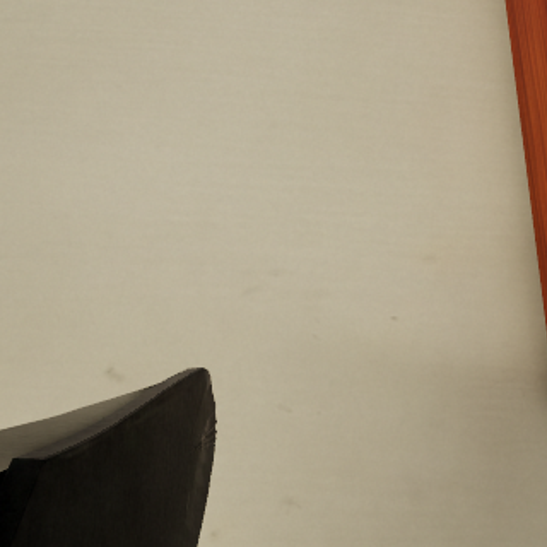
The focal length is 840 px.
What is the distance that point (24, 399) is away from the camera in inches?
10.40

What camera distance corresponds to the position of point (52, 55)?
31.5 centimetres

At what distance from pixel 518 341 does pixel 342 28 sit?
0.460 ft

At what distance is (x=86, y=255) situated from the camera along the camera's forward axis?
11.14 inches

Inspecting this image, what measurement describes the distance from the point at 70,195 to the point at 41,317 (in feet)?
0.142

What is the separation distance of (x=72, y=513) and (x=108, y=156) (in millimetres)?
237

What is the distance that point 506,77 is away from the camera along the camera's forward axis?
31.7cm

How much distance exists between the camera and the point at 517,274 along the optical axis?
0.930 feet

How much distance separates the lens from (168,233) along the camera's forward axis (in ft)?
0.941

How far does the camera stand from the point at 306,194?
294mm

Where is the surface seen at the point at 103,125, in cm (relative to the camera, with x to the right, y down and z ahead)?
(-6.0, -5.3, 30.3)

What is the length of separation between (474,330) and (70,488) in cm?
21.9

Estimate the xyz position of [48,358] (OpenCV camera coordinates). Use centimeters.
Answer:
(-6.7, 2.5, 26.9)

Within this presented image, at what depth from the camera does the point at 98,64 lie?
31.4 cm

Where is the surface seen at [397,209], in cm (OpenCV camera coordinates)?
(4.3, -2.3, 29.3)

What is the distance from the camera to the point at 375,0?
33.1 cm
